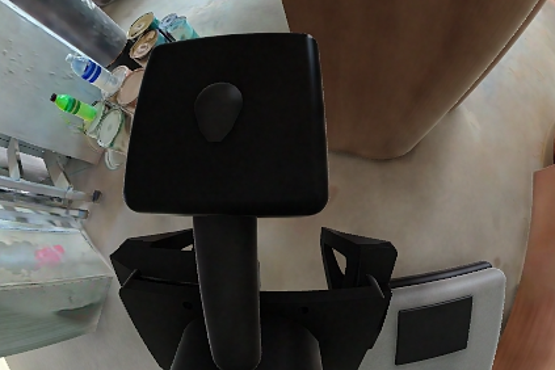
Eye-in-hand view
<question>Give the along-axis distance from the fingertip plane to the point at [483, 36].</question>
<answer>approx. 4.2 cm</answer>
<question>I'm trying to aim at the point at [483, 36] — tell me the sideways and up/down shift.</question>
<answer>24.0 cm right, 20.2 cm up</answer>
